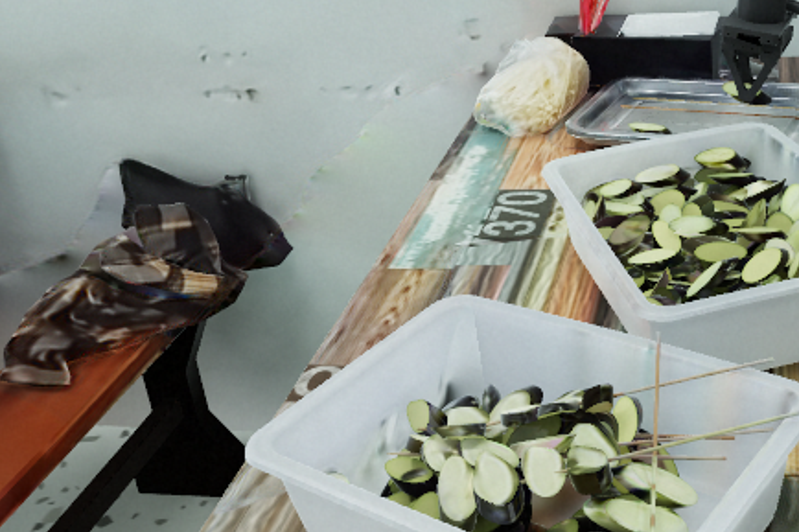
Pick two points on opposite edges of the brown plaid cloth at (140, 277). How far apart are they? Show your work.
Physical size ≈ 33.7 cm
Endpoints: (5, 345), (216, 239)
Apparent size = √((216 - 5)² + (345 - 239)²) = 236 px
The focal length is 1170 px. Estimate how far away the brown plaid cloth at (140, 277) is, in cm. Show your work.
Depth = focal length × physical size / apparent size = 1170 × 33.7 / 236 = 167.1 cm
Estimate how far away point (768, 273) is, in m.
0.966
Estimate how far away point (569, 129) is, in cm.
142.3
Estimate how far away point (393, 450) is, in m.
0.879
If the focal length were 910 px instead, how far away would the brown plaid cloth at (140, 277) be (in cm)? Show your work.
Depth = focal length × physical size / apparent size = 910 × 33.7 / 236 = 129.9 cm
